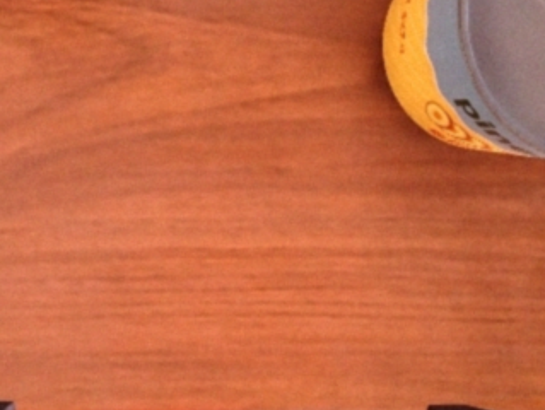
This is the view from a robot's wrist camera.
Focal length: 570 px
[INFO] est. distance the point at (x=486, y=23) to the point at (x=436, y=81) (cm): 1.9
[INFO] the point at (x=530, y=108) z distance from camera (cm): 12.9
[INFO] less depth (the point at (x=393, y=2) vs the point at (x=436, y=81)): point at (x=436, y=81)
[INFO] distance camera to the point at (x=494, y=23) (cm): 12.5
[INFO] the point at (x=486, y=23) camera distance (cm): 12.4
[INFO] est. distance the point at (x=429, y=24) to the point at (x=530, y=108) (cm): 3.0
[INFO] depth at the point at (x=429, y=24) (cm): 13.4
